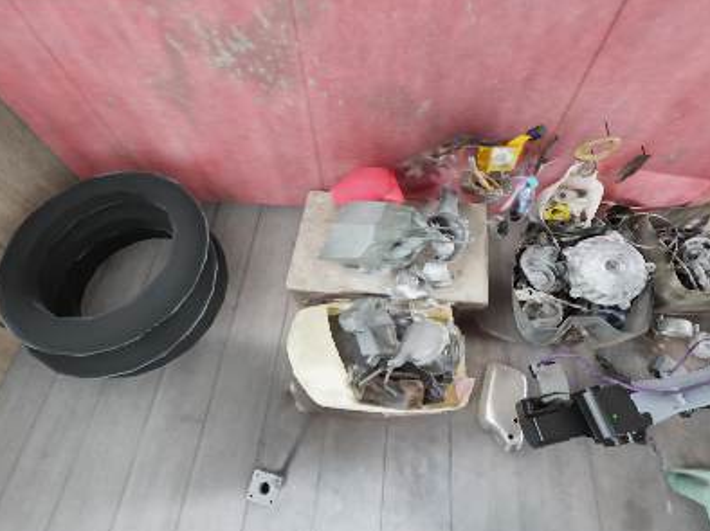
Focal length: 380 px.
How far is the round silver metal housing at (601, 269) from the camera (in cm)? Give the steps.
Actual size ≈ 17.5 cm
Edge pixels: (579, 296), (625, 243)
Size in the image = √((625 - 579)² + (296 - 243)²) = 70 px
Depth = focal length · actual size / size in the image = 380 · 17.5 / 70 = 95.0 cm
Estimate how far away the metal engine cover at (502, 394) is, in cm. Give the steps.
Actual size ≈ 18.8 cm
Edge pixels: (498, 442), (506, 365)
Size in the image = √((506 - 498)² + (442 - 365)²) = 77 px
Depth = focal length · actual size / size in the image = 380 · 18.8 / 77 = 92.8 cm
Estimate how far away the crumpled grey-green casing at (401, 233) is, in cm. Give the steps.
Actual size ≈ 15.5 cm
Edge pixels: (395, 266), (406, 207)
Size in the image = √((406 - 395)² + (266 - 207)²) = 60 px
Depth = focal length · actual size / size in the image = 380 · 15.5 / 60 = 98.2 cm
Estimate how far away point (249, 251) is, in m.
1.249
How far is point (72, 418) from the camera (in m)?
1.040
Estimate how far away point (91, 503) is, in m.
0.939
